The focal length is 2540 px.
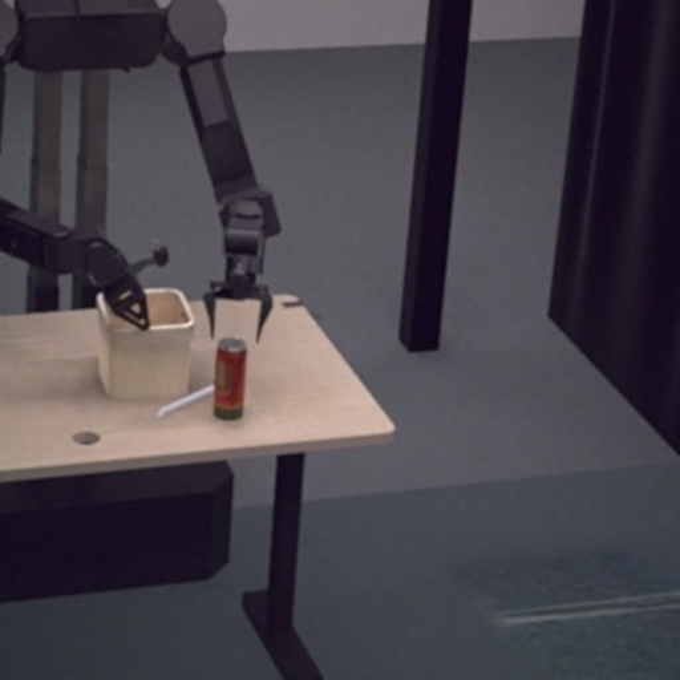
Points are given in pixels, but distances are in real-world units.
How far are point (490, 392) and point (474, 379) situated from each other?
76 mm

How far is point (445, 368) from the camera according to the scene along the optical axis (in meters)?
6.224

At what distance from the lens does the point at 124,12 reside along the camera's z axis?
4.664 m

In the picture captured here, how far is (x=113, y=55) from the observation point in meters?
4.767

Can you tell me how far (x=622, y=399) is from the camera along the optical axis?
20.149 feet

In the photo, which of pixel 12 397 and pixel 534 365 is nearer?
pixel 12 397

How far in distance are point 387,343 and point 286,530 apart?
1.497m

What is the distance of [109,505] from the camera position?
16.487 ft

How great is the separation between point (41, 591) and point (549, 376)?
5.443ft

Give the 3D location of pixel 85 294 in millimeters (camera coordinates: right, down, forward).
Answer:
(-511, -92, 5104)

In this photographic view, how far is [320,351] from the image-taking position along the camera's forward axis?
482.5 cm

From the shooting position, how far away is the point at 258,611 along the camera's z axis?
5.070 meters

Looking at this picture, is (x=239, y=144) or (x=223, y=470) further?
(x=223, y=470)

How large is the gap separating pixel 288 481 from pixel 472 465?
1009mm

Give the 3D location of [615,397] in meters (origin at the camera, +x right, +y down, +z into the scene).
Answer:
(0.667, 0.140, 6.145)

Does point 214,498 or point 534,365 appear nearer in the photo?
point 214,498

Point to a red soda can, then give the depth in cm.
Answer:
(233, 348), 447.5 cm

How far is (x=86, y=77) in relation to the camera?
4.931m
